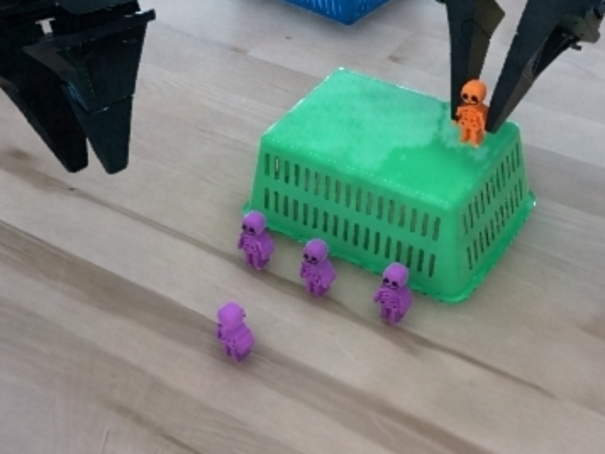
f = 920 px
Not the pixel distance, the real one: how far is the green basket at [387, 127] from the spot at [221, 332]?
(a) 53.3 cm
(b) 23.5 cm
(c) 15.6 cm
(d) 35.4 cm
(c) 15.6 cm
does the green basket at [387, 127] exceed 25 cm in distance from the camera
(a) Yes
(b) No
(a) Yes
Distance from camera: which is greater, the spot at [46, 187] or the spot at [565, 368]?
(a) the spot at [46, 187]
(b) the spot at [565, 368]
(a) the spot at [46, 187]
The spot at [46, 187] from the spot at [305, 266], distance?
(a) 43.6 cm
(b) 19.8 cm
(b) 19.8 cm
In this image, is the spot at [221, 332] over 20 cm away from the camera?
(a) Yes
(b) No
(a) Yes
